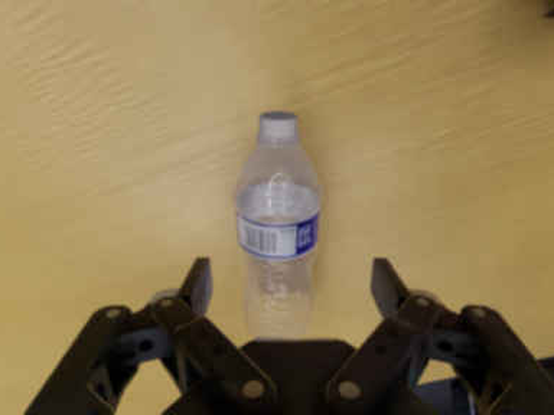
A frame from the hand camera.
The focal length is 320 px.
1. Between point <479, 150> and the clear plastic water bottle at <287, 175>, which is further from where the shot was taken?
point <479, 150>
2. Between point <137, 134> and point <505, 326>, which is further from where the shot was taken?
point <137, 134>
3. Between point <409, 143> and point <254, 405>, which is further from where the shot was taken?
point <409, 143>
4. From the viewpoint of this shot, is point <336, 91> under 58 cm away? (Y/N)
Y
